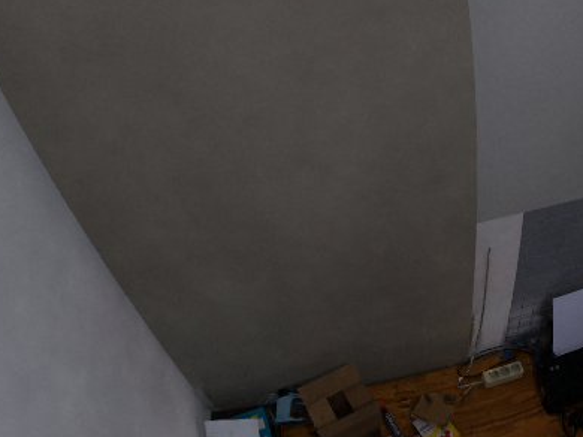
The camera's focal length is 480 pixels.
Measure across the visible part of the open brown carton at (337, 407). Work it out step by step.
Real span ≈ 20.3 cm
Edges: (312, 420), (369, 392)
Apparent span = √((369 - 312)² + (420 - 392)²) = 64 px
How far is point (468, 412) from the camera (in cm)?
154.1
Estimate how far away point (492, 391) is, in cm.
156.8
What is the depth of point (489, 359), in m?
1.665
